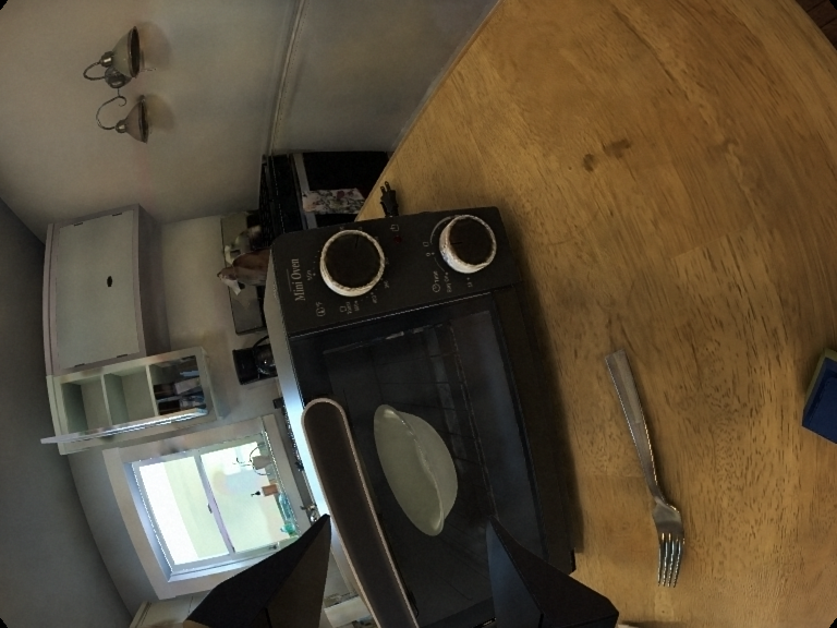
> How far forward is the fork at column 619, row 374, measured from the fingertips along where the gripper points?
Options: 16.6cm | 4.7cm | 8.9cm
8.9cm
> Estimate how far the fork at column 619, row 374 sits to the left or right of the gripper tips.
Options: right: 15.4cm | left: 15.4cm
right: 15.4cm
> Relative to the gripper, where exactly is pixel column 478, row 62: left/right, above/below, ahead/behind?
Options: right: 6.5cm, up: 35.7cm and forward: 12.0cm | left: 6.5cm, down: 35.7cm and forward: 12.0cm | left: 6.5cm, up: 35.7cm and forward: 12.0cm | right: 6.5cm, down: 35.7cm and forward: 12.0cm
right: 6.5cm, up: 35.7cm and forward: 12.0cm
